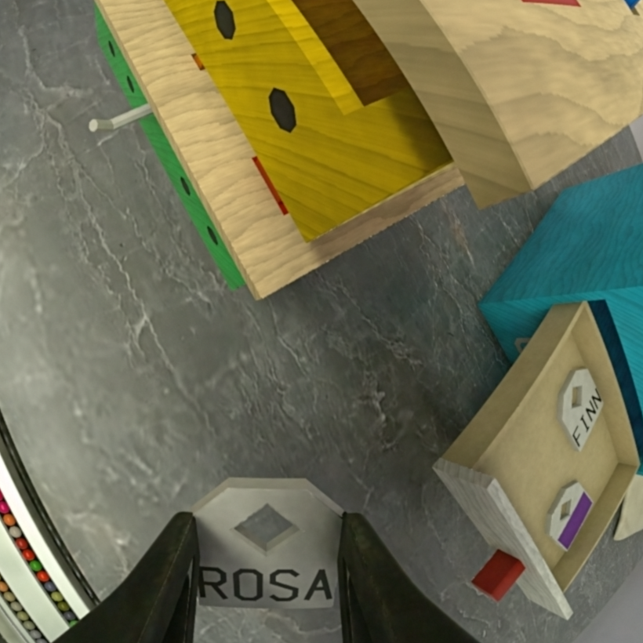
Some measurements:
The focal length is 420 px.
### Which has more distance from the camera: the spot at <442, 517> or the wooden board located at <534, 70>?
spot at <442, 517>

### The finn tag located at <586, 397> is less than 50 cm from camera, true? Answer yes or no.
Yes.

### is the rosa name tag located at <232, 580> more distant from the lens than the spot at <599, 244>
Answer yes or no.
No.

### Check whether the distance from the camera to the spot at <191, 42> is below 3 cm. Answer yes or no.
No.

